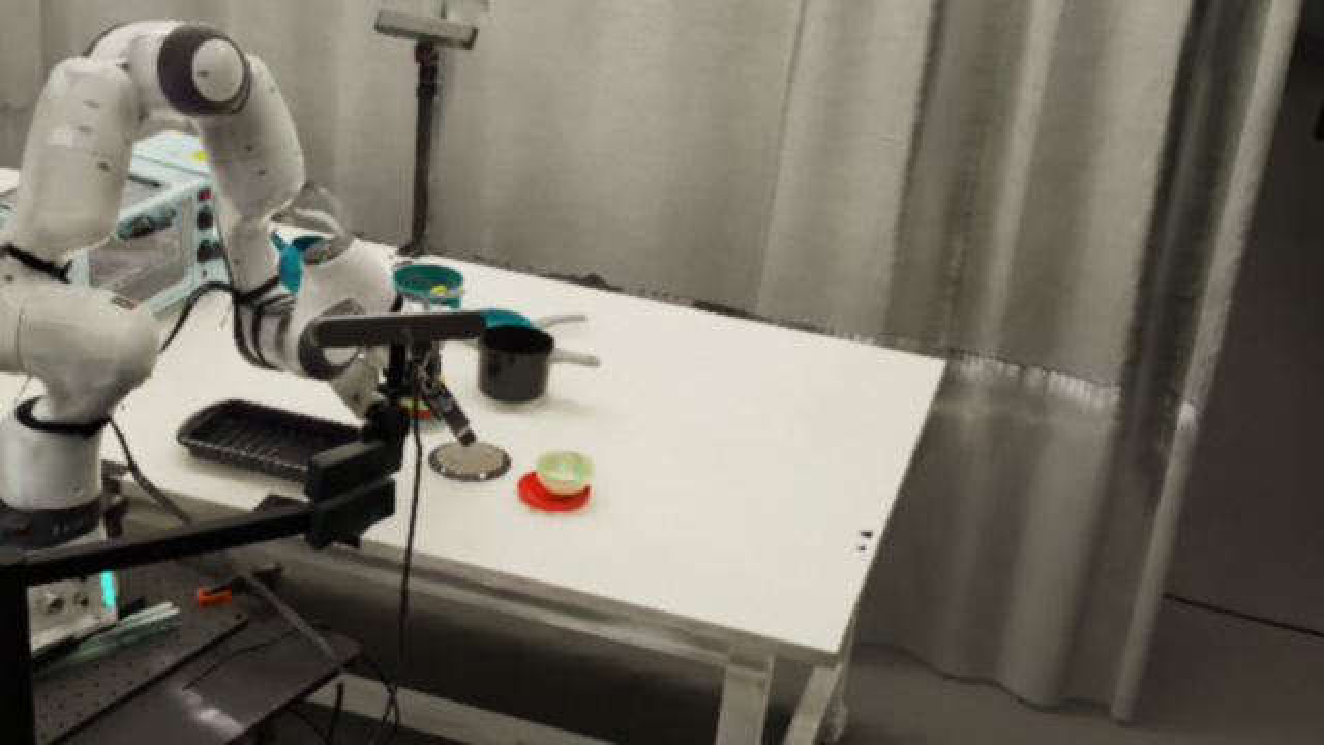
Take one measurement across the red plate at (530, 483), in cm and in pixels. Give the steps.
Real size: about 9.7 cm
Opposite edges: (517, 484), (585, 503)
Size in pixels = sqrt((585 - 517)^2 + (503 - 484)^2) = 71 px
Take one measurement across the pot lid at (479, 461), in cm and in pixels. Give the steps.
Real size: about 11.2 cm
Opposite edges: (428, 461), (510, 461)
Size in pixels = 510 - 428 = 82 px
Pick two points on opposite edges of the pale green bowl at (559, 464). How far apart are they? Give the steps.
Real size: about 7.5 cm
Opposite edges: (537, 472), (593, 472)
Size in pixels = 593 - 537 = 56 px
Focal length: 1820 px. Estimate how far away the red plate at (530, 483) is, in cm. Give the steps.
Distance = focal length * real size / size in pixels = 1820 * 9.7 / 71 = 248.6 cm
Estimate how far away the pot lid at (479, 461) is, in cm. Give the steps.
Distance = focal length * real size / size in pixels = 1820 * 11.2 / 82 = 248.6 cm
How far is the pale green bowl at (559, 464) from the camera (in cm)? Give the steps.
Distance = focal length * real size / size in pixels = 1820 * 7.5 / 56 = 243.8 cm
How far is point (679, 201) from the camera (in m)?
3.225
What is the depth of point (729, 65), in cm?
311.0
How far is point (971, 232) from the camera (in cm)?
322.6
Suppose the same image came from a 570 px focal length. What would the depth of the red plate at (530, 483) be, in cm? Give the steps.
Distance = focal length * real size / size in pixels = 570 * 9.7 / 71 = 77.9 cm
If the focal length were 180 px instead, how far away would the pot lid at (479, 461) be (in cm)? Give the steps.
Distance = focal length * real size / size in pixels = 180 * 11.2 / 82 = 24.6 cm
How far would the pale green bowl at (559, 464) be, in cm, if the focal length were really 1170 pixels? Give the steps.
Distance = focal length * real size / size in pixels = 1170 * 7.5 / 56 = 156.7 cm
